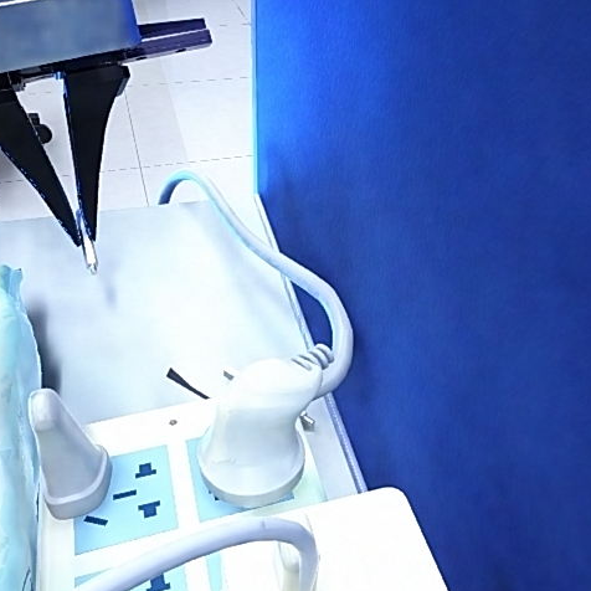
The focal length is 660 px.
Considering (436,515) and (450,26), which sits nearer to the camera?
(450,26)

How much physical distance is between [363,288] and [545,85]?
12.7 cm

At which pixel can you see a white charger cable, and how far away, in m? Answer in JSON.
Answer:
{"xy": [215, 541], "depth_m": 0.094}

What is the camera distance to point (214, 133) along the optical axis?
209.3 cm

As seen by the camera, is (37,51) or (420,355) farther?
(37,51)

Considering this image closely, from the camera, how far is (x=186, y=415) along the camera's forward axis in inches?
10.05

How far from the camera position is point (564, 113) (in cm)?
10.8

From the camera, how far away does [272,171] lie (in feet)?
1.22

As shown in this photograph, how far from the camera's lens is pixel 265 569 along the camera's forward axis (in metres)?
0.14

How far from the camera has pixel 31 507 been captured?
22.4 cm

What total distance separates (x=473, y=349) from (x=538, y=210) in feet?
0.15

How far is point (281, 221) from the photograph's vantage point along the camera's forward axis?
365mm

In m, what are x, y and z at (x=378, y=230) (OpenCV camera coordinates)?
(0.026, -0.021, 0.208)

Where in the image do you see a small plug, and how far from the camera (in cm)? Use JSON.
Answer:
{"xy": [77, 482], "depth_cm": 21.9}

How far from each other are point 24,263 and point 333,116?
21.7 centimetres

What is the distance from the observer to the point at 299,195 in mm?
311

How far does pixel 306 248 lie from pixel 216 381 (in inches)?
2.94

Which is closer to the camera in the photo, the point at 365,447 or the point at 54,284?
the point at 365,447

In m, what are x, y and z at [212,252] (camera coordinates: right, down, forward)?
(-0.048, -0.025, 0.385)

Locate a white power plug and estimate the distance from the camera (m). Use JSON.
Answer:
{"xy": [261, 435], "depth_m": 0.223}
